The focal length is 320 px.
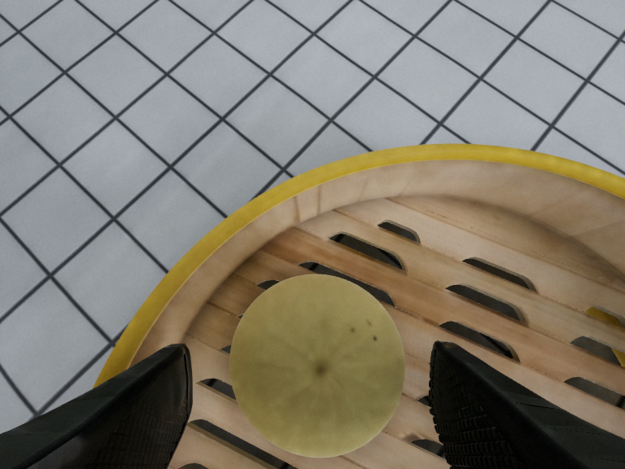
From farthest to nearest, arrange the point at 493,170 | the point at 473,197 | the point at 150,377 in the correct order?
the point at 473,197 → the point at 493,170 → the point at 150,377

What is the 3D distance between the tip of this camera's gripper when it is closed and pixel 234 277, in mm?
52

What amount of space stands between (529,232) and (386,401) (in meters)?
0.095

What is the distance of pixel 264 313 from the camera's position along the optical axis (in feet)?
0.309

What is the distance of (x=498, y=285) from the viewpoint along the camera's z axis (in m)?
0.126

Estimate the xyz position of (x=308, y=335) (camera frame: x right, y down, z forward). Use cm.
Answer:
(-0.1, 2.8, 8.7)

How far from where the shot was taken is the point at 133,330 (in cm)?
8.6

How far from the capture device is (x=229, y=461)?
4.41 inches

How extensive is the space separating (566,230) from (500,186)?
0.037 metres

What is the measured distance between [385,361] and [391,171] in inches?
2.41

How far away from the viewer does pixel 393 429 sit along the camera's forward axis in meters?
0.114

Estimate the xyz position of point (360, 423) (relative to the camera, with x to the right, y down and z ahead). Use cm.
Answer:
(1.3, 5.1, 8.5)

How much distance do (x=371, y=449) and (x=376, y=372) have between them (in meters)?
0.046

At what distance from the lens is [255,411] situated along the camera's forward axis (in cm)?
8.8

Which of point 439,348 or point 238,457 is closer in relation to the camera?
point 439,348

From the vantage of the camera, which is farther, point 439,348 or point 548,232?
point 548,232

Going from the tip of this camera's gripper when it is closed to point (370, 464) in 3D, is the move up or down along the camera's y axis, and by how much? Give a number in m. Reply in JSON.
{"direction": "down", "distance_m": 0.040}

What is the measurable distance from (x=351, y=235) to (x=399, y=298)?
3.2cm

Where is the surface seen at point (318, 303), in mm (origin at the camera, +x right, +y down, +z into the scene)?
(2, 20, 92)

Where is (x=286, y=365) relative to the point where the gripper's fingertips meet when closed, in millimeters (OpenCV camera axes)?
(-6, -5, -10)

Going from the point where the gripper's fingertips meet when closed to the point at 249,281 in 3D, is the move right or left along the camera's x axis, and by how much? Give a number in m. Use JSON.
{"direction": "left", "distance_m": 0.025}

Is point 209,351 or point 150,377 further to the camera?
point 209,351

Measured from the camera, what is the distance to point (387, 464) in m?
0.111

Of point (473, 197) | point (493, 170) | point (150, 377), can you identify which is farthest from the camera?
point (473, 197)

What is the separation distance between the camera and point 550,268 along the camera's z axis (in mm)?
128

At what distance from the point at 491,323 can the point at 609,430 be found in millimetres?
52

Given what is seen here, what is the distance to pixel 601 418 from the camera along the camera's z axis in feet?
0.374
